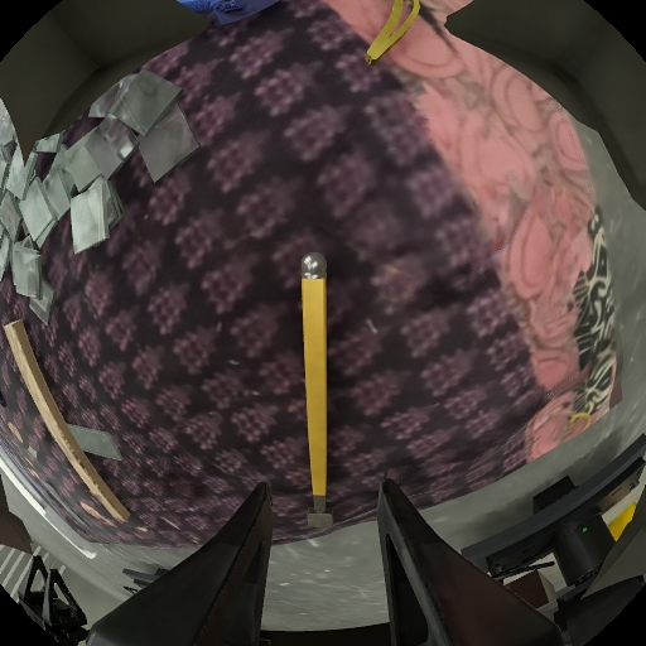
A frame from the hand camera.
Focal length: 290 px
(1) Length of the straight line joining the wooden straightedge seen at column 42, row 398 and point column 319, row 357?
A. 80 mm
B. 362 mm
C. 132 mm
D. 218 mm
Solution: D. 218 mm
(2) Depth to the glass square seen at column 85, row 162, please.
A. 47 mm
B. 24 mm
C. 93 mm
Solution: C. 93 mm
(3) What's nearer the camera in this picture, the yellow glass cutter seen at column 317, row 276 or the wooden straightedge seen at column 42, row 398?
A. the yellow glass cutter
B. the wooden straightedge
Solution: A. the yellow glass cutter
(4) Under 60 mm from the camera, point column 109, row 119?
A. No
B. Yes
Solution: A. No
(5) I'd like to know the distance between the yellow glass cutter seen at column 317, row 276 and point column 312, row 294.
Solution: 7 mm
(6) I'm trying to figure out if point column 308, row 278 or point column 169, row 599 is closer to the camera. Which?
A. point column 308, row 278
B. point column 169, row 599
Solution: B. point column 169, row 599
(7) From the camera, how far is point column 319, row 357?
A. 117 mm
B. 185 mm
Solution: A. 117 mm
